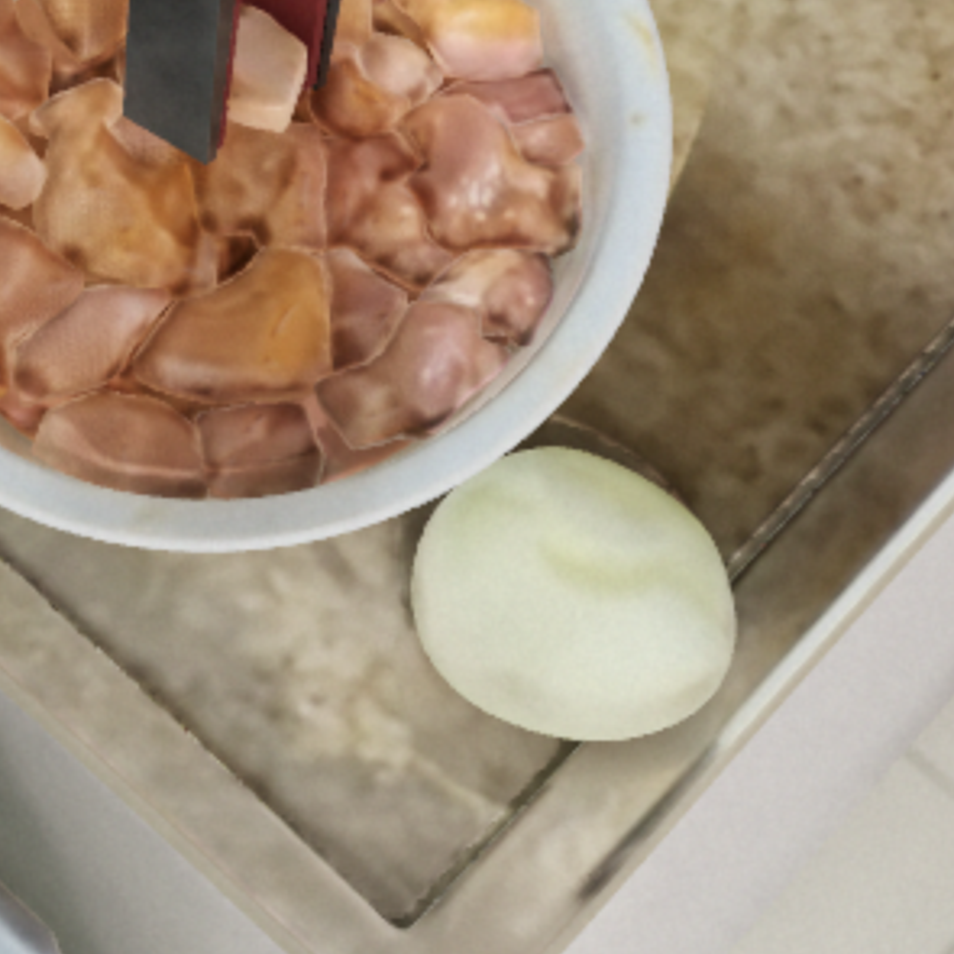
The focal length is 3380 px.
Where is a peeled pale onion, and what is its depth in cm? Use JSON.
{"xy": [635, 648], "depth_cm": 75.6}
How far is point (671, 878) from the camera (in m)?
1.16
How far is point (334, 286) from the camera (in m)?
0.79
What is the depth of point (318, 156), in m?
0.79
